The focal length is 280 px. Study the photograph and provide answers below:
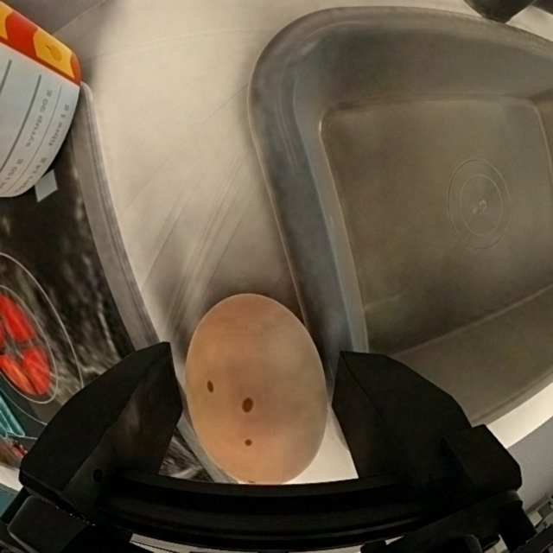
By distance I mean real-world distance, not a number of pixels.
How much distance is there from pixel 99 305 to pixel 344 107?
0.475 feet

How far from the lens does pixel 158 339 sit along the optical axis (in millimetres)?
87

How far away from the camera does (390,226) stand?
14.2 centimetres

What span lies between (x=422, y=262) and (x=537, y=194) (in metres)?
0.120

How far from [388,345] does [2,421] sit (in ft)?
0.819

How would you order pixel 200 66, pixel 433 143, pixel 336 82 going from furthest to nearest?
pixel 433 143 → pixel 336 82 → pixel 200 66

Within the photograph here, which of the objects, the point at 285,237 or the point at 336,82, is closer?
the point at 285,237

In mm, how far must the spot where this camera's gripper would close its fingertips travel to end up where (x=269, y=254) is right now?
39

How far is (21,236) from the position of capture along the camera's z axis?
0.075 meters

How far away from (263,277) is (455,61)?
0.128 metres

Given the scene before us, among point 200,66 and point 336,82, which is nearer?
point 200,66

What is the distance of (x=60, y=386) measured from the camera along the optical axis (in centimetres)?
8.9

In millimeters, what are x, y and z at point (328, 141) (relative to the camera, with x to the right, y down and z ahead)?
(27, -70, 132)

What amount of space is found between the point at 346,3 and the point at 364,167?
85mm

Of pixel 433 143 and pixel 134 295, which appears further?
pixel 433 143

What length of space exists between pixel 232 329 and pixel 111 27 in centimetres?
11.7

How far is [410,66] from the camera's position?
87 mm

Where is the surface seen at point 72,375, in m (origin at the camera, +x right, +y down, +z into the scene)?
(-0.084, 0.041, 0.088)

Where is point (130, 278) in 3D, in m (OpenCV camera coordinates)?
(-0.047, 0.001, 0.081)

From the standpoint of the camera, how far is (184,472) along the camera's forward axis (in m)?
0.099

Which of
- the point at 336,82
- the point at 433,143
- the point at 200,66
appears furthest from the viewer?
the point at 433,143

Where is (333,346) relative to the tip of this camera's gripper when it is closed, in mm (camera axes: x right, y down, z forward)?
(23, -11, 6)

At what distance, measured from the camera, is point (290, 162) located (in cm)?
7.0

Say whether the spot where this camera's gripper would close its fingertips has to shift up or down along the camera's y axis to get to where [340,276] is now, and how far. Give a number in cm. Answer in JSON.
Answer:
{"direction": "up", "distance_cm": 3.2}

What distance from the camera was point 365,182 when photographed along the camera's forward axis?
0.137 metres

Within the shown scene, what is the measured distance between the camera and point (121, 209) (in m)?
0.078

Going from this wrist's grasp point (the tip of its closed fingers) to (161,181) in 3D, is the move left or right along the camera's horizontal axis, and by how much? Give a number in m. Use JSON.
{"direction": "left", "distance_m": 0.029}
